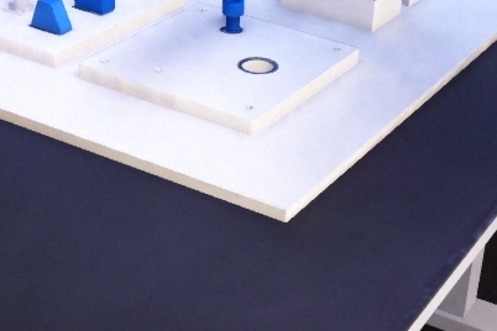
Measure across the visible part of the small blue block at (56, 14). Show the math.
True span: about 1.9 cm
Opposite edges: (34, 8), (69, 19)
Apparent span = sqrt((69 - 34)^2 + (19 - 8)^2) = 37 px
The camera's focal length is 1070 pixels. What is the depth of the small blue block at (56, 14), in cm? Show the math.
Depth = focal length * true span / apparent span = 1070 * 1.9 / 37 = 54.9 cm
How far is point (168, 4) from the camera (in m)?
0.643
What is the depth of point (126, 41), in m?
0.585
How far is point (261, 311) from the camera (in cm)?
41.4
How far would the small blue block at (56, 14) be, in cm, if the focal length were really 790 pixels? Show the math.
Depth = focal length * true span / apparent span = 790 * 1.9 / 37 = 40.6 cm
